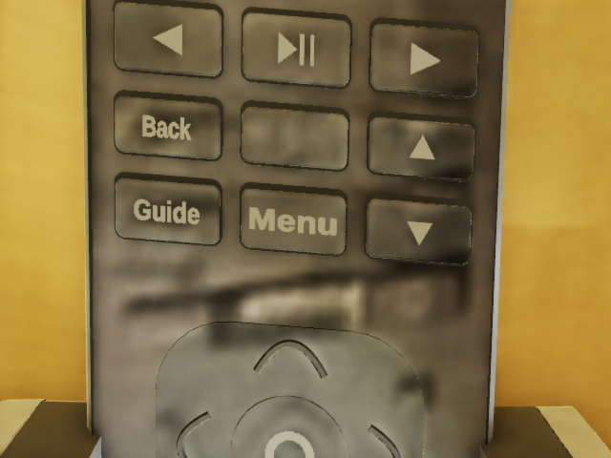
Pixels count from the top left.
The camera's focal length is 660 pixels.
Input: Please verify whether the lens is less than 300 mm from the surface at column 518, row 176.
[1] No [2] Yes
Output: 2
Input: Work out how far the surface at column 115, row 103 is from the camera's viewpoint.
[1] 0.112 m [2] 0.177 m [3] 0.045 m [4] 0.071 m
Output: 4
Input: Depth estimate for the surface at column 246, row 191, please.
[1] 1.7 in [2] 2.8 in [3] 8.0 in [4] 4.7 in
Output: 2
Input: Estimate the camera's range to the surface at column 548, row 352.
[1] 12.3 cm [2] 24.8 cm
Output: 1
